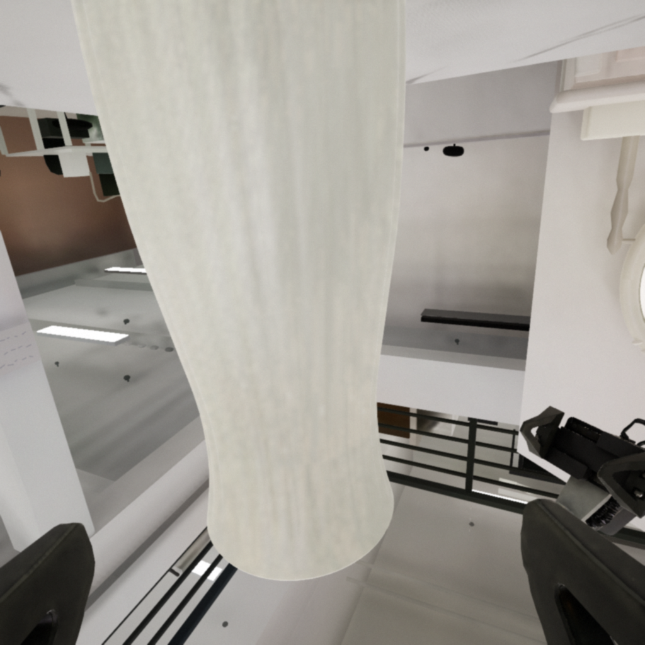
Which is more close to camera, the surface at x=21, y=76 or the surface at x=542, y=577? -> The surface at x=542, y=577
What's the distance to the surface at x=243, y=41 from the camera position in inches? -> ~3.6 inches
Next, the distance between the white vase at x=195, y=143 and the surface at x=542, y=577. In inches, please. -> ~4.7 inches
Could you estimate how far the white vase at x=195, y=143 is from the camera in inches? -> ~3.9 inches
